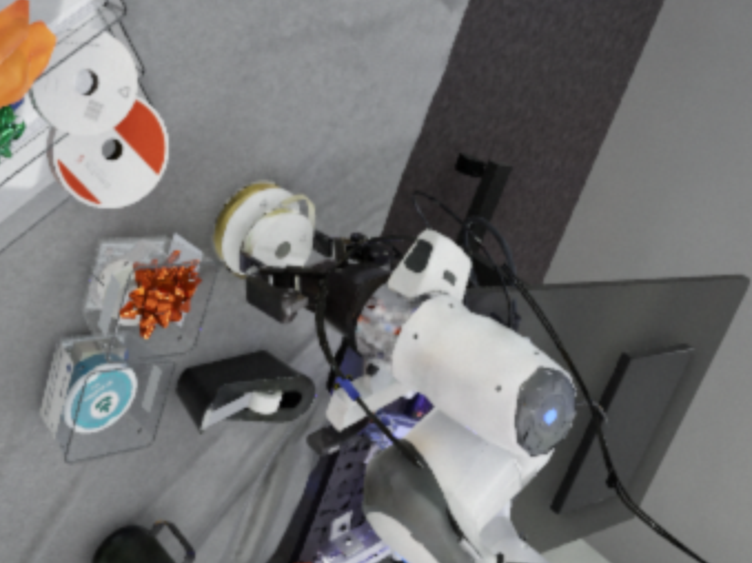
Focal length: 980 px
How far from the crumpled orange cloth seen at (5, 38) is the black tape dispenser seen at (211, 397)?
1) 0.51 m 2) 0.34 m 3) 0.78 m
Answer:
1)
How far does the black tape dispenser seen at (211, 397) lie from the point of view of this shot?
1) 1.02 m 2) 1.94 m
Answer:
1)
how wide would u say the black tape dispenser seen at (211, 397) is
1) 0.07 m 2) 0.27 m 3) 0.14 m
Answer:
1)
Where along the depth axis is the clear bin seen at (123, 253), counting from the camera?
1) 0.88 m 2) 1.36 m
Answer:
1)
